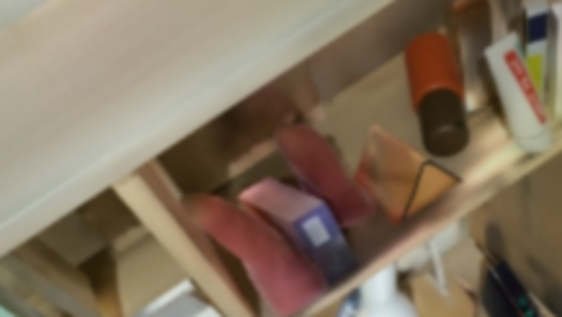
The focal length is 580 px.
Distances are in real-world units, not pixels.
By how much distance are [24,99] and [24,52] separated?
0.214ft

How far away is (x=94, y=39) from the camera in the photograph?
439 millimetres

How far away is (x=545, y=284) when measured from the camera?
89.5 centimetres

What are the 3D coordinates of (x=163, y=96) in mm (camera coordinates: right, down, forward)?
(-72, -36, 361)

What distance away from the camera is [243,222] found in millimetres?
429

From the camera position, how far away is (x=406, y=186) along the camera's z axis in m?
0.55

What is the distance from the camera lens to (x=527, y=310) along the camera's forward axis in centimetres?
83.8

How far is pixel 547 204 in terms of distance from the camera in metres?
0.75

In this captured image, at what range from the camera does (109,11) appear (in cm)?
46.0

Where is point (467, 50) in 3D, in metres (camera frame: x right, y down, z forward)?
(0.181, -0.101, 0.585)

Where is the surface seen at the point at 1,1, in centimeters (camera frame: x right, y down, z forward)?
(-23.8, -13.0, 50.7)

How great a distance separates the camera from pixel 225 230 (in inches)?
16.59

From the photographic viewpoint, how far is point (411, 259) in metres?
1.04
